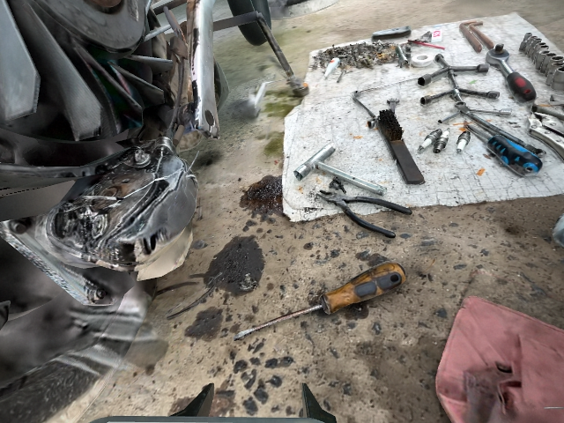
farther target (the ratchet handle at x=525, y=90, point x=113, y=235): The ratchet handle at x=525, y=90
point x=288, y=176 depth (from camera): 63.1 centimetres
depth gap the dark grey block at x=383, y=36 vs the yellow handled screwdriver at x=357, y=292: 70.8 centimetres
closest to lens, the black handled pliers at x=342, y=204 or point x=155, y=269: Point x=155, y=269
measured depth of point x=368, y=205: 52.6 centimetres
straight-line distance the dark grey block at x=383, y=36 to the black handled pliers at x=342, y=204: 87.4 centimetres
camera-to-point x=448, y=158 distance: 57.3 centimetres
